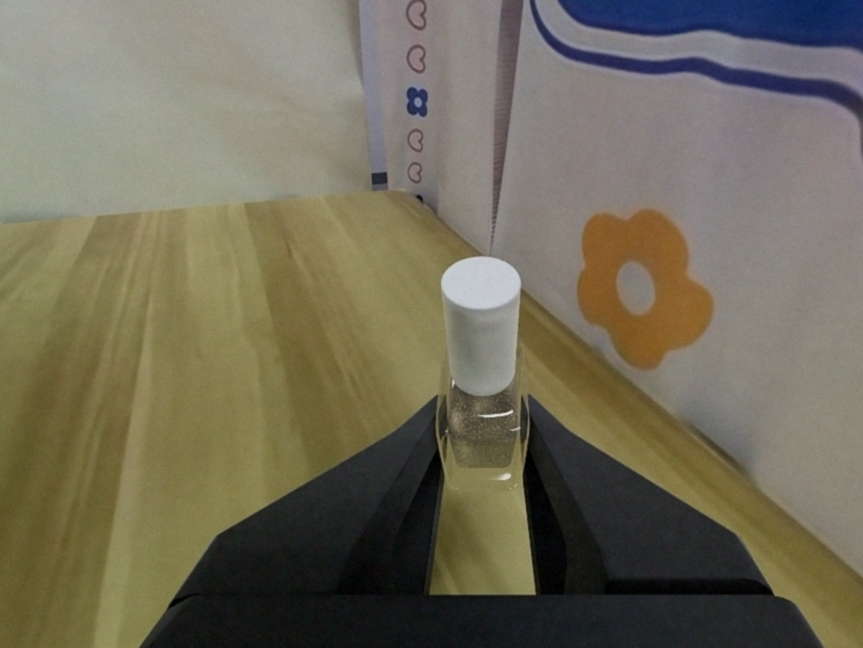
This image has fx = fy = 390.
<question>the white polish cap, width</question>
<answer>0.015m</answer>
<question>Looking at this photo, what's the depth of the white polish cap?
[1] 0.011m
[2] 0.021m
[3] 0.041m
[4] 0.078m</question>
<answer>[4] 0.078m</answer>
